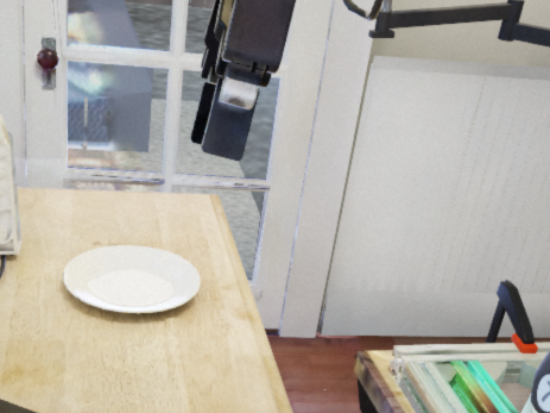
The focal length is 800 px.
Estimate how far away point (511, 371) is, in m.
1.03
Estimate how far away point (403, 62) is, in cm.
224.6
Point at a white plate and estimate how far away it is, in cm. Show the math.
Pixel: (121, 286)
Edges: (63, 279), (200, 279)
Size in pixels = 200 - 63 = 137 px
Actual size ≈ 17.2 cm
Depth = focal length · actual size / size in pixels = 800 · 17.2 / 137 = 100.4 cm
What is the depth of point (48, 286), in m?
1.01
